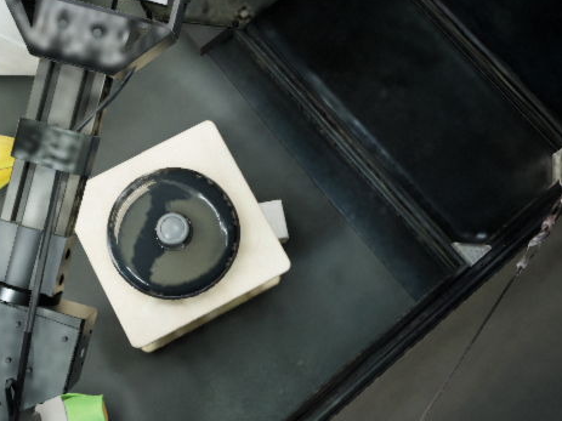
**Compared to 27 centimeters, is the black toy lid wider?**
no

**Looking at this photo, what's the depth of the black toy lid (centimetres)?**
67.6

